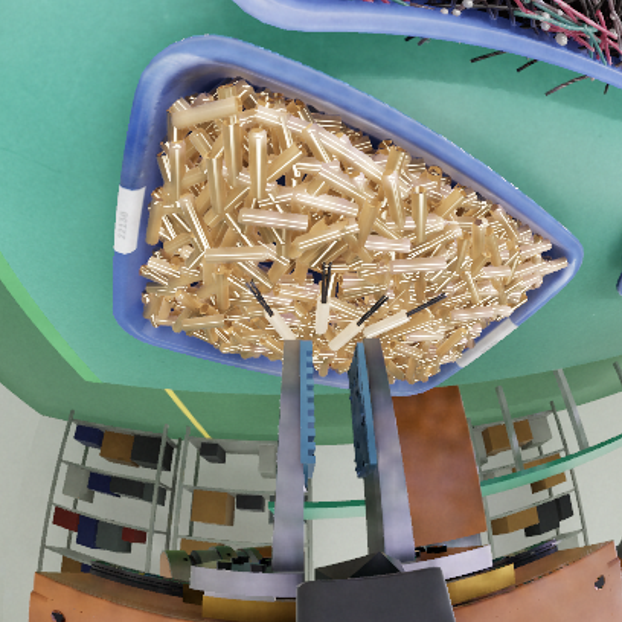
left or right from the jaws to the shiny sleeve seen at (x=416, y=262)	right
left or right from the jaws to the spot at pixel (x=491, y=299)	right
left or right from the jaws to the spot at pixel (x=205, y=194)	left
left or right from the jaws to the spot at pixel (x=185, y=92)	left
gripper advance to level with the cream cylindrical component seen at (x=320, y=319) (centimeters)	3
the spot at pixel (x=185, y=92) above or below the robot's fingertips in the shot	above
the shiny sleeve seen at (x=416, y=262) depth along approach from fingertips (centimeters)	3
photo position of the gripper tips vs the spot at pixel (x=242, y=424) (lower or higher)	higher
